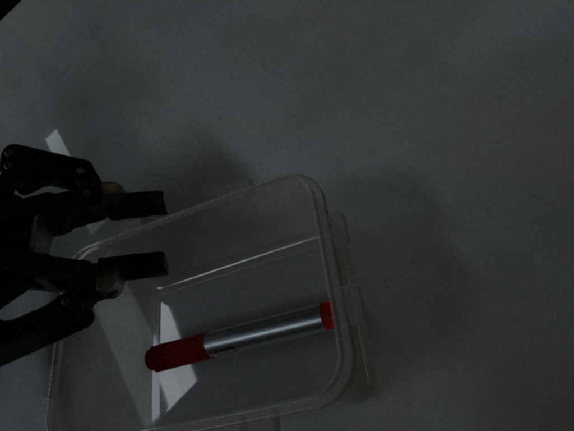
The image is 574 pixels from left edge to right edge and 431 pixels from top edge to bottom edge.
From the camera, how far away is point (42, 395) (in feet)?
1.175

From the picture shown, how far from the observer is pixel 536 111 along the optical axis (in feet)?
0.928

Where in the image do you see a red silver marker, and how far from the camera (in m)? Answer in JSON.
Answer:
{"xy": [248, 335], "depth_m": 0.279}

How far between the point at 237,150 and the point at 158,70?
0.166m

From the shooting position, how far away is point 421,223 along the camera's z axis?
28.5 cm

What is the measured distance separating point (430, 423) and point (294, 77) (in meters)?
0.279

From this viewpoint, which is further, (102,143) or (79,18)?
(79,18)

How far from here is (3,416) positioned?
0.366 meters

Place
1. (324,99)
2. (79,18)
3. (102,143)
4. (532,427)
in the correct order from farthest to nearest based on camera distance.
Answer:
(79,18), (102,143), (324,99), (532,427)

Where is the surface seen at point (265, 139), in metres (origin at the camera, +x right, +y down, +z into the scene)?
(-0.018, -0.062, 0.370)

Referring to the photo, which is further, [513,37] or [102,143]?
[102,143]

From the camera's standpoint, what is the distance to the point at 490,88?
303mm

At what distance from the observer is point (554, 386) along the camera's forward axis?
222mm

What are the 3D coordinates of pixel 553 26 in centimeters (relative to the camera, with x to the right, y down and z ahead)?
(17.8, -12.7, 30.2)

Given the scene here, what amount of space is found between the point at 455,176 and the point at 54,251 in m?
0.358

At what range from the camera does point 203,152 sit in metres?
0.394

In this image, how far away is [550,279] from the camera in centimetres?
24.2

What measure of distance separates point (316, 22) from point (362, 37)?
0.053 m
